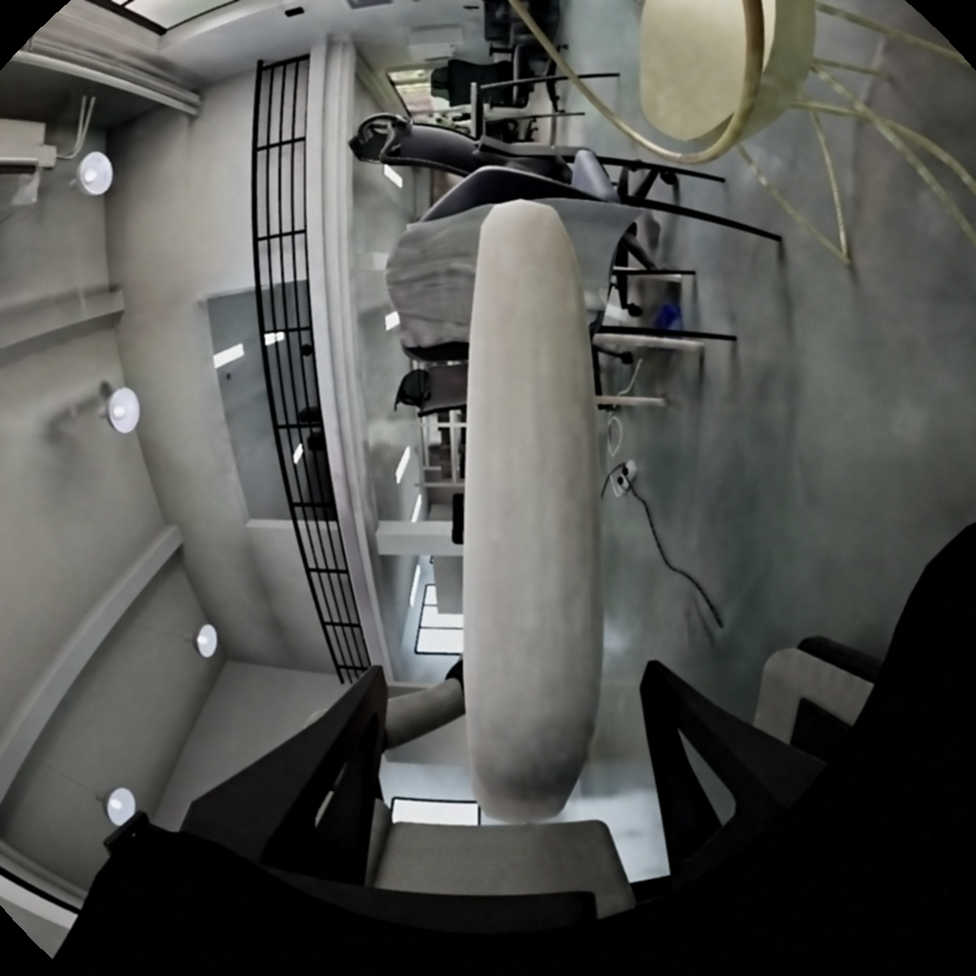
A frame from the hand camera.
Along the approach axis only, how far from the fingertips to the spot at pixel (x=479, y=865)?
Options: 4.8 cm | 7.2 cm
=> 7.2 cm
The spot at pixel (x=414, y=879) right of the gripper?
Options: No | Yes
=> No
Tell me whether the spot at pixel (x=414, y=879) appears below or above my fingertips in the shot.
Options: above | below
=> below
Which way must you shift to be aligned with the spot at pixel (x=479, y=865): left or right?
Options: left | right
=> left
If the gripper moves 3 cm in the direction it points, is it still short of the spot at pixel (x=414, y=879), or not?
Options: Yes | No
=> Yes
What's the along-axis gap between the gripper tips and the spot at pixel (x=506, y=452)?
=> 0.9 cm
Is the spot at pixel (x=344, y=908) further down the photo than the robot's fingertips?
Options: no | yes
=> yes
